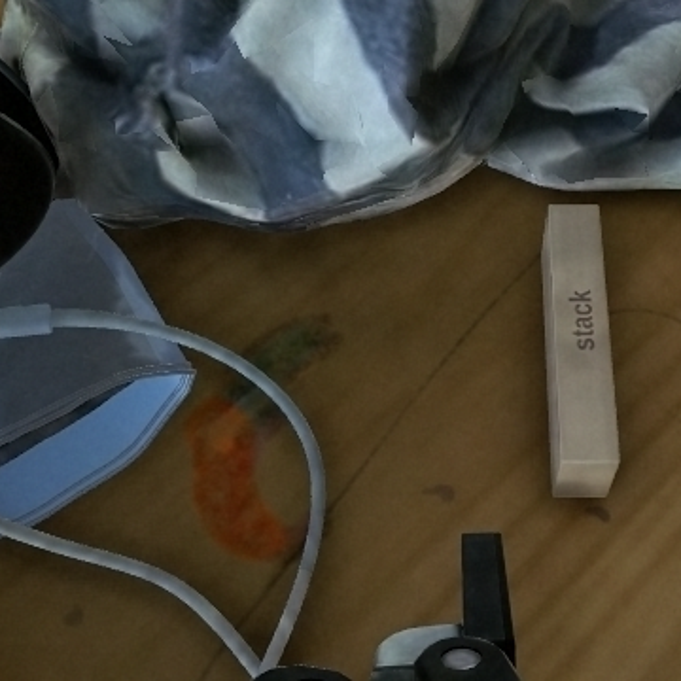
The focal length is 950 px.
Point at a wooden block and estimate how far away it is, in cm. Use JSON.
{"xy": [585, 296], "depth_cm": 24.5}
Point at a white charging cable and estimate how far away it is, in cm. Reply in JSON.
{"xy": [2, 318], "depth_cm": 22.6}
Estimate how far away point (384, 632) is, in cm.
22.7
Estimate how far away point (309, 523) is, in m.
0.240
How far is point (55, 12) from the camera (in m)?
0.235
